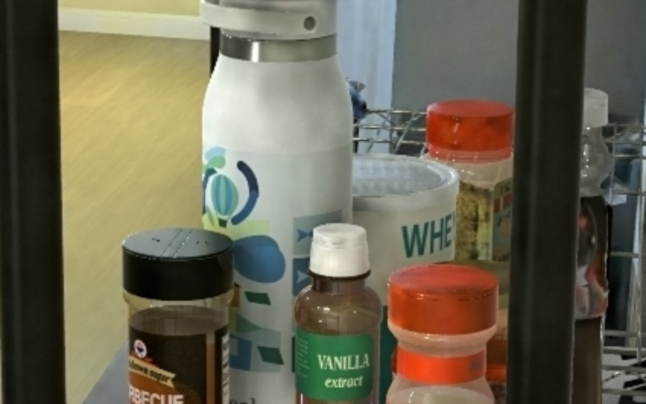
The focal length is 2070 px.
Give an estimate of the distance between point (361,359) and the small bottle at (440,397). Looks like 0.056 m.
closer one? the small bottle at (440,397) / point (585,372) The small bottle at (440,397).
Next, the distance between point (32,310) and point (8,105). Straight line: 0.093 m.
